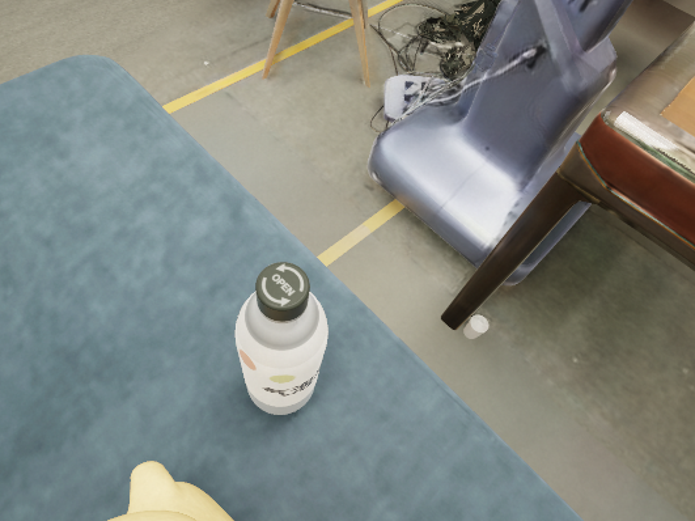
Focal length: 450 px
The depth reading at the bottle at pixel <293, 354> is 10.9in.
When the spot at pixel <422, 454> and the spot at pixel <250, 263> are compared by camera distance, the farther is the spot at pixel <250, 263>.
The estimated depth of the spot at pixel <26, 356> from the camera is 15.9in.
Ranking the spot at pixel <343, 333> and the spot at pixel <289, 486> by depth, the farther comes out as the spot at pixel <343, 333>.
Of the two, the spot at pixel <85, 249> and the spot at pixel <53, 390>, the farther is the spot at pixel <85, 249>.
